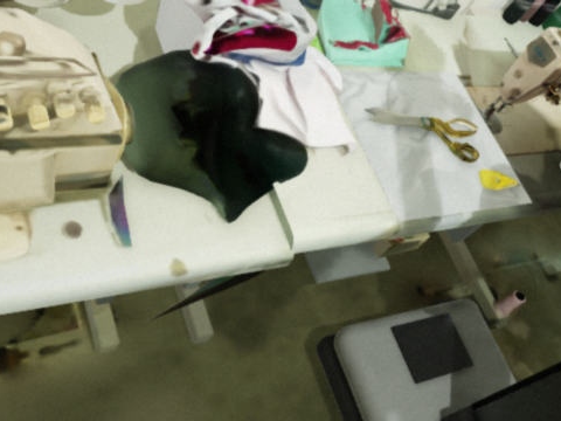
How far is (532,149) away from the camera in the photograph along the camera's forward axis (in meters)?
1.325

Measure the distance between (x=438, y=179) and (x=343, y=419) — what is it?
725 mm

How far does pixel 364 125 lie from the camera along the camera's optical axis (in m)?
1.148

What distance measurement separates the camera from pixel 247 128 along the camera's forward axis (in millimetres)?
960

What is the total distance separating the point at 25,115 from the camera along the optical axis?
72.9 centimetres

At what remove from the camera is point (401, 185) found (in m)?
1.105

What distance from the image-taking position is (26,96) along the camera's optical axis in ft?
2.281

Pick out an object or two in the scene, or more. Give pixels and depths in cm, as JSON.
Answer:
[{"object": "pink thread spool", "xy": [505, 305], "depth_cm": 199.8}, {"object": "pale pink cloth", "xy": [310, 101], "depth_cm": 103.8}, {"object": "mint green box", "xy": [355, 19], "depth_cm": 127.7}]

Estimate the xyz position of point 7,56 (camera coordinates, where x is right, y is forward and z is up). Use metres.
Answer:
(-0.293, 0.687, 0.165)

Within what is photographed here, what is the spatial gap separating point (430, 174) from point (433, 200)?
5.8 centimetres

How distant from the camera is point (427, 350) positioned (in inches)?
63.60

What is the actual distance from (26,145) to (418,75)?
822mm

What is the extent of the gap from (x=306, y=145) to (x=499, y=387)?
1014 millimetres

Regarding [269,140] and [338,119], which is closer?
[269,140]

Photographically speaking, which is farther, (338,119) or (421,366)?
(421,366)

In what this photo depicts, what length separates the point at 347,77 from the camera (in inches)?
47.37

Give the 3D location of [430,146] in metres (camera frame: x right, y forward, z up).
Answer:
(0.279, 1.193, 0.119)

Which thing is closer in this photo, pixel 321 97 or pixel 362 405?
pixel 321 97
